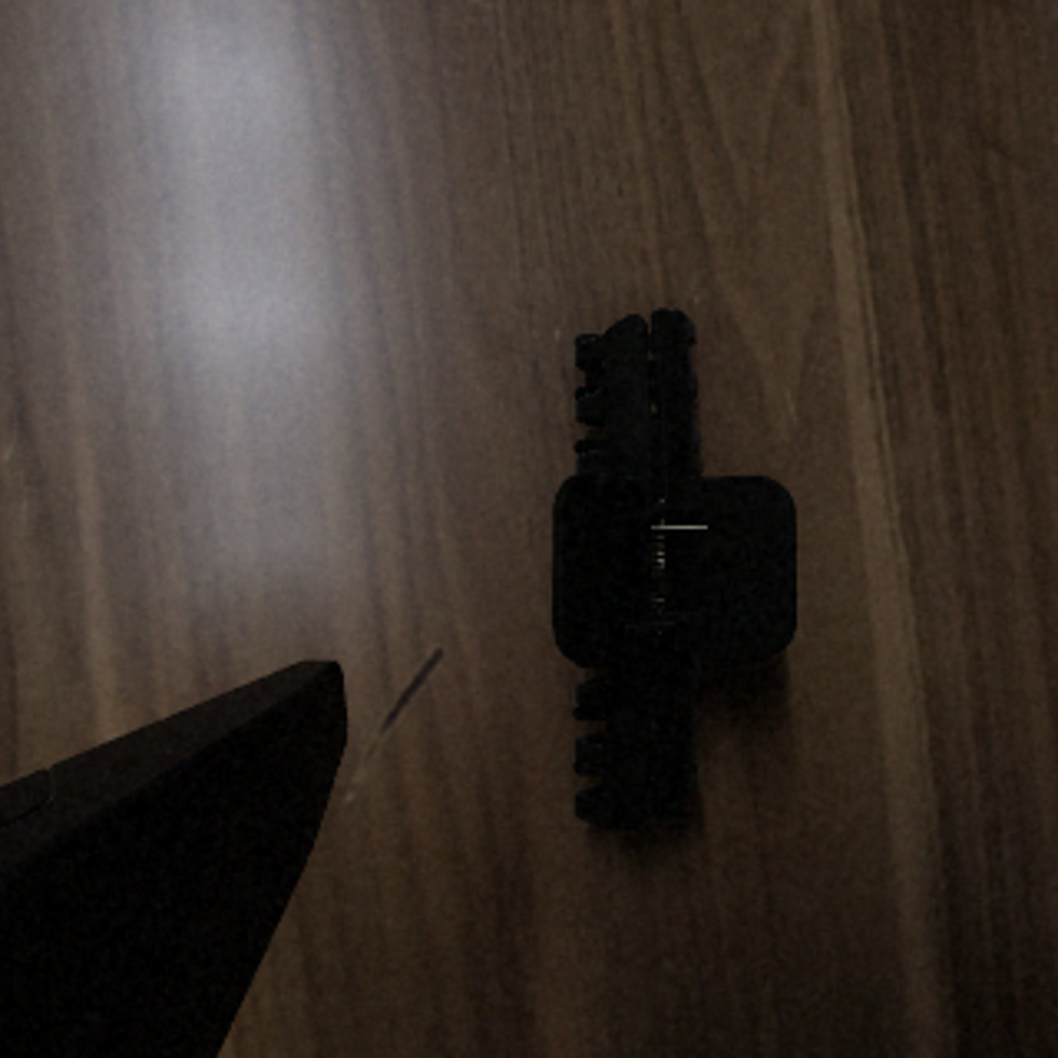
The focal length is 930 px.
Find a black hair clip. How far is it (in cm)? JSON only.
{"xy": [636, 573], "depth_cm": 17.7}
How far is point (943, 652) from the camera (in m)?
0.233
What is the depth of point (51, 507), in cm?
19.4
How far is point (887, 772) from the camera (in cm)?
22.9
